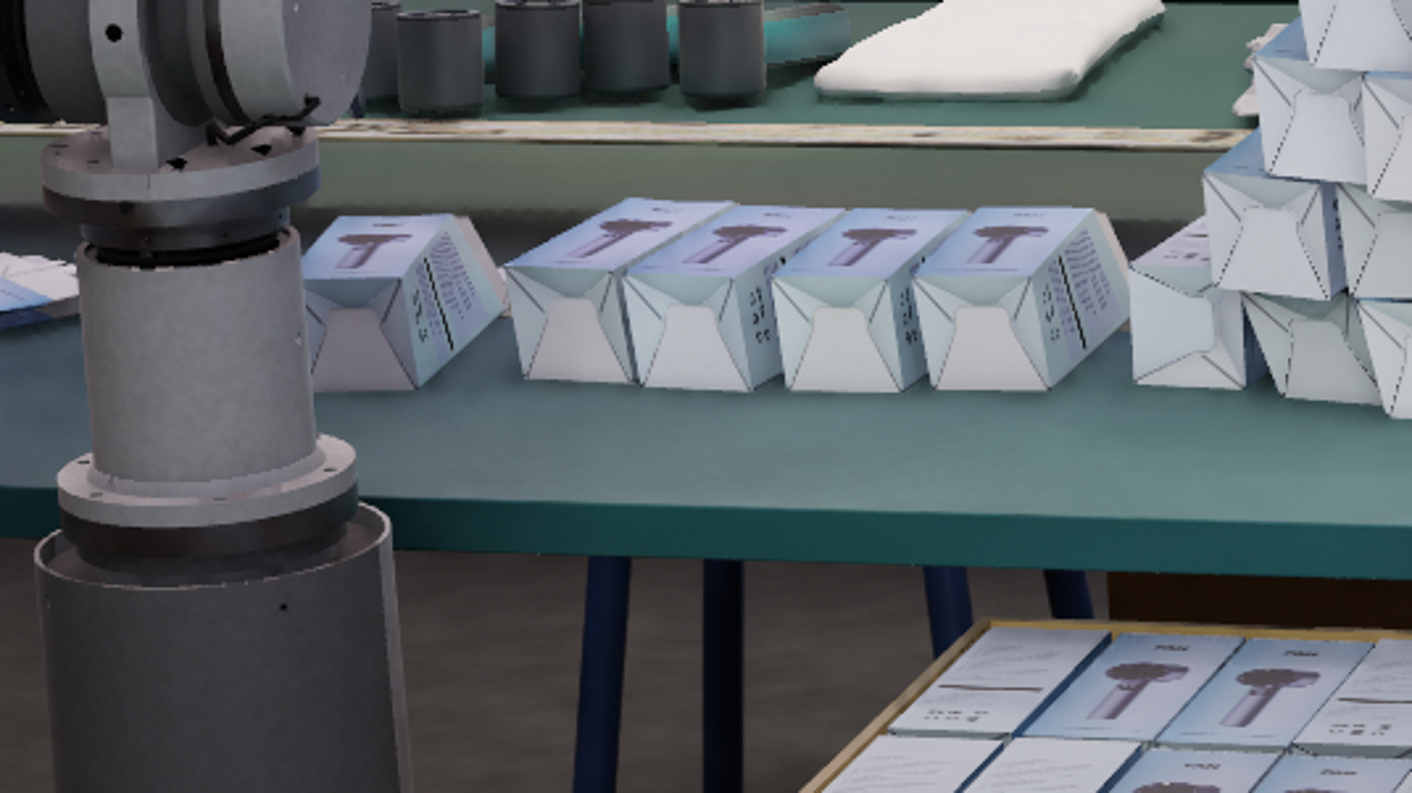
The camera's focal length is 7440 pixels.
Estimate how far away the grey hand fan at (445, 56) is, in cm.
435.9
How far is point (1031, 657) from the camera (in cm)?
337.0
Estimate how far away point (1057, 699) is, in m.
3.312
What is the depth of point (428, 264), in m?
3.712
